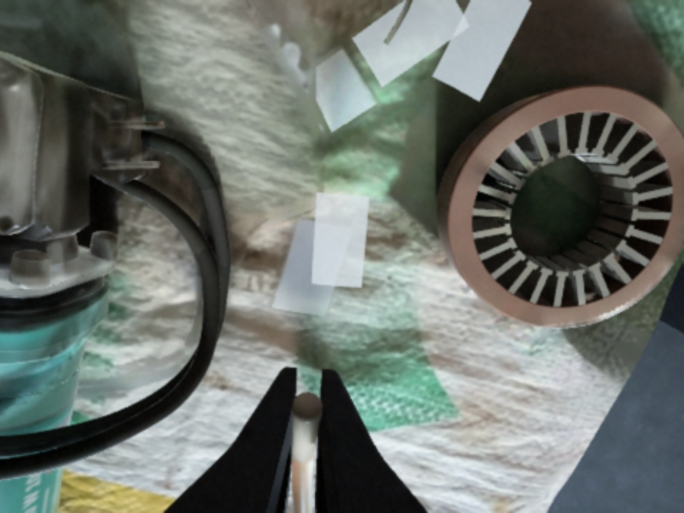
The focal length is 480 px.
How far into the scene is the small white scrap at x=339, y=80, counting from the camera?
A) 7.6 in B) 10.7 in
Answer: A) 7.6 in
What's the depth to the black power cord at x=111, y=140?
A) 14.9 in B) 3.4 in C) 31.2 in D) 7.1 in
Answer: D) 7.1 in
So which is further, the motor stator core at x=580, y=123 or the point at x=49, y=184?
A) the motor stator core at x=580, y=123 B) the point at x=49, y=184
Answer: A) the motor stator core at x=580, y=123
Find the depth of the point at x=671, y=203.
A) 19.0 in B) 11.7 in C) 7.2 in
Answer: C) 7.2 in
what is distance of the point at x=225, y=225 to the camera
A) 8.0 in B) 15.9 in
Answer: A) 8.0 in
